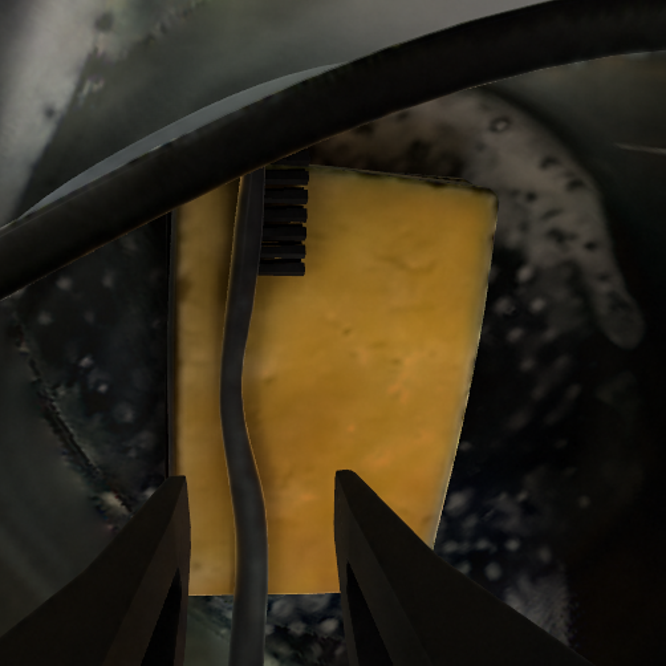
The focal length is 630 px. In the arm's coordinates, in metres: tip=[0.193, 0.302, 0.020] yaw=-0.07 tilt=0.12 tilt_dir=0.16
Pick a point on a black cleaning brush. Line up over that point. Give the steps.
Black cleaning brush: pixel (243, 621)
Going straight down, the gripper lands at: (240, 397)
Error right in the picture ≈ -0.003 m
Error up in the picture ≈ -0.062 m
Picture right, in the arm's axes = (cos(yaw), sin(yaw)) = (cos(-0.07), sin(-0.07)) = (0.998, -0.070)
Picture up, in the arm's axes = (-sin(yaw), cos(yaw)) = (0.070, 0.998)
Move = error right * picture right + error up * picture up = -0.003 * (0.998, -0.070) + (-0.062) * (0.070, 0.998) = (-0.007, -0.062) m
Goal = tip + move = (0.193, 0.302) + (-0.007, -0.062) = (0.186, 0.240) m
Length of the move = sqrt((-0.007)^2 + (-0.062)^2) = 0.062 m
Already lined up (within 0.02 m)? 0.062 >= 0.02, so no
